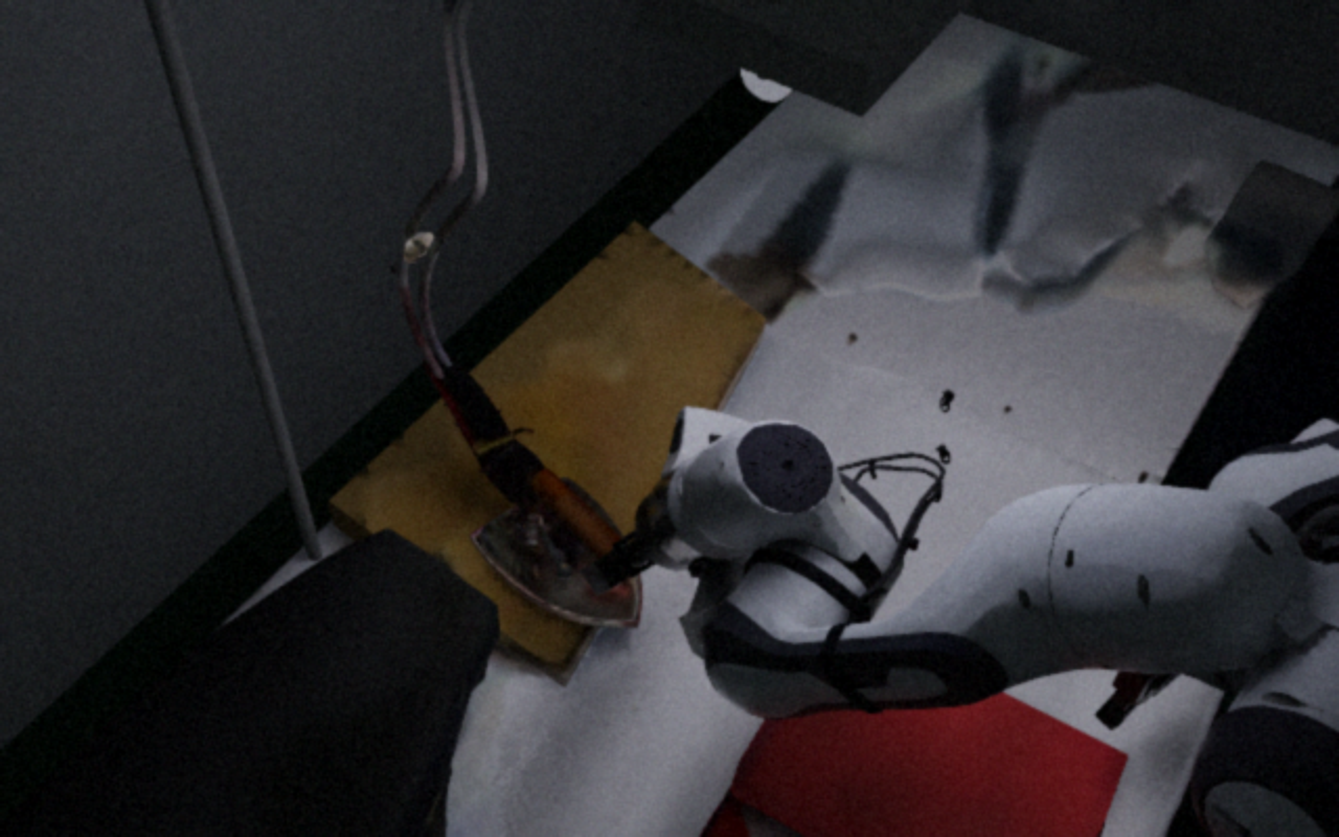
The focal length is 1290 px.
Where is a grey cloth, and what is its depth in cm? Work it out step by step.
Location: (1287, 231)
Edges: (1228, 206), (1305, 259)
Size in the image = √((1305 − 1228)² + (259 − 206)²) = 93 px
Actual size ≈ 13.2 cm
Depth = focal length × actual size ÷ size in the image = 1290 × 13.2 ÷ 93 = 183.1 cm
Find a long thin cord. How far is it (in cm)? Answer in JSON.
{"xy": [411, 252], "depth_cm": 111.7}
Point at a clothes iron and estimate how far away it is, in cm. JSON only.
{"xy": [559, 524], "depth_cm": 138.2}
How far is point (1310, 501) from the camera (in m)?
0.968
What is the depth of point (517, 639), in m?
1.353
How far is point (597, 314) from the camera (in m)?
1.637
